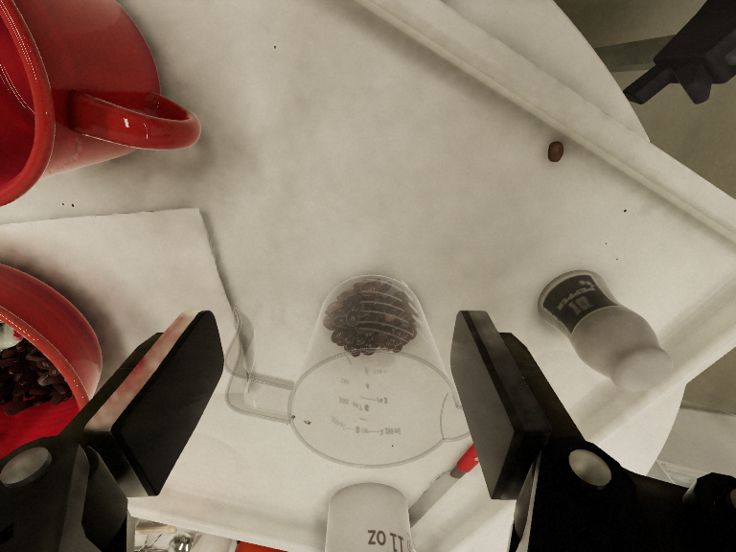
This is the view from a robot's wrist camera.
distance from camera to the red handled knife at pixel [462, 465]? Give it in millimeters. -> 303 mm.
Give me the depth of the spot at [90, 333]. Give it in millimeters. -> 219 mm.
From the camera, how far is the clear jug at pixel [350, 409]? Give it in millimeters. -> 206 mm.
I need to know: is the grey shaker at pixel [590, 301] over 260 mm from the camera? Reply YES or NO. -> NO.
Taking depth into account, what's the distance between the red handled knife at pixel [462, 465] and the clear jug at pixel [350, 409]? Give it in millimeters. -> 163 mm.
